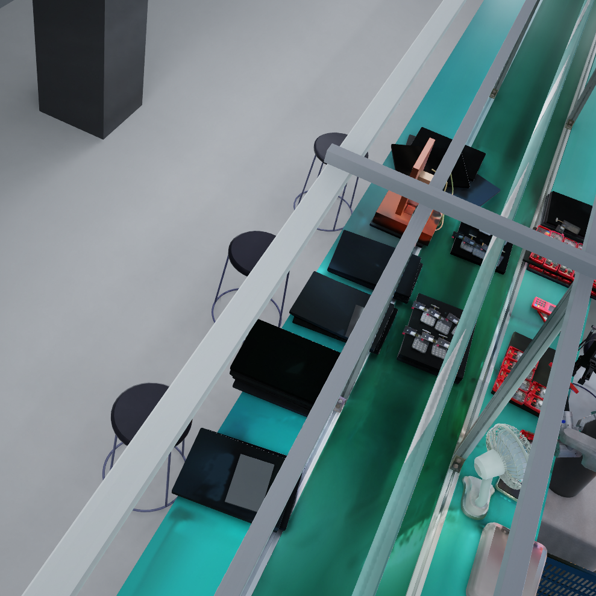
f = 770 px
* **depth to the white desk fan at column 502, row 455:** 2.4 m
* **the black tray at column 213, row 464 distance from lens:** 2.4 m
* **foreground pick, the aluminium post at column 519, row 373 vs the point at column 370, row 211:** the aluminium post at column 519, row 373
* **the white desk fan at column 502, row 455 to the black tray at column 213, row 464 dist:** 0.9 m
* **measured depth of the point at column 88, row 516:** 1.3 m
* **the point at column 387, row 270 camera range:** 1.8 m
